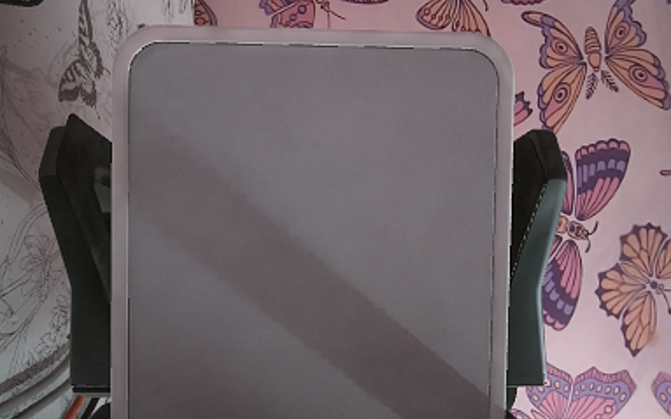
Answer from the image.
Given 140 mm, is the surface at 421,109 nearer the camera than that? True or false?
true
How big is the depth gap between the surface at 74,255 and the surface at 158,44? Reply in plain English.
It's 25 mm farther away.
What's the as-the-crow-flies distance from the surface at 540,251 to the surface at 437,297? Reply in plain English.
Around 38 mm.
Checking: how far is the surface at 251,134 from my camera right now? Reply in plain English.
Around 79 mm.
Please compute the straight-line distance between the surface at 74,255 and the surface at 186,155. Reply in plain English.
Best guess: 45 mm.
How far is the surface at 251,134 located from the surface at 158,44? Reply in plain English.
Around 21 mm.
